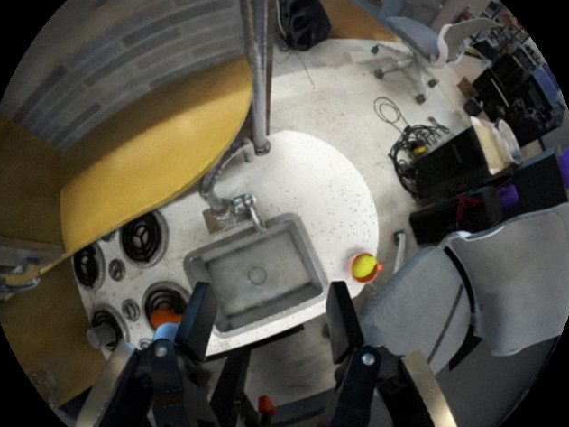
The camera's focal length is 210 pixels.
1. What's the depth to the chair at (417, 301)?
approx. 48.8 cm
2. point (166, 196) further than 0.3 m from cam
no
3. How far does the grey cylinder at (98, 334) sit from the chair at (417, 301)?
approx. 80.8 cm
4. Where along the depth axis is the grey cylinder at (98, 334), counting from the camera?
approx. 25.8 cm
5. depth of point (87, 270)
approx. 33.3 cm
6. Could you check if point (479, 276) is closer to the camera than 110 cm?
yes
